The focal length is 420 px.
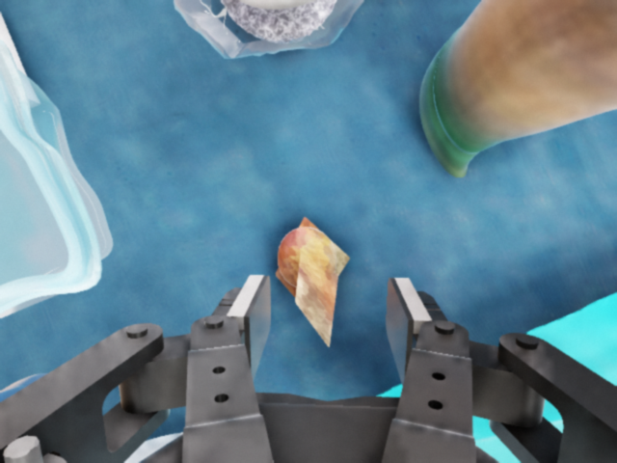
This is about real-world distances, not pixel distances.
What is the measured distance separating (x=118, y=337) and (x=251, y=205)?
0.408 feet

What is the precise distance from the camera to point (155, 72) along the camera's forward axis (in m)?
0.22

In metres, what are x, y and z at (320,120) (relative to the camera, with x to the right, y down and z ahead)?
(0.006, -0.058, 0.221)

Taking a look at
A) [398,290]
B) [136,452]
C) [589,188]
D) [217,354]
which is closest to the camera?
[217,354]

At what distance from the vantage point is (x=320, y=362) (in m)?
0.22

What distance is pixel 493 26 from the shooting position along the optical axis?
0.13 meters

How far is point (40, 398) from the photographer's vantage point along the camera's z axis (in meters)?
0.08

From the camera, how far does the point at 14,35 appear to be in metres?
0.23

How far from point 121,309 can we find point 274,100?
0.447 ft

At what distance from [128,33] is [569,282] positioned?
262 millimetres

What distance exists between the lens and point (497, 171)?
0.712 feet

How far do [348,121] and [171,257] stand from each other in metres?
0.12

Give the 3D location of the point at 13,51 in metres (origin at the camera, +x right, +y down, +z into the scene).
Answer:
(-0.155, -0.095, 0.223)

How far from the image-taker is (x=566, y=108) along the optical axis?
13.6cm

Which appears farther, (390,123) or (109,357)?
(390,123)

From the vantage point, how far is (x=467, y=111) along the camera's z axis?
0.17 meters

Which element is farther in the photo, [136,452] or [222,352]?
[136,452]
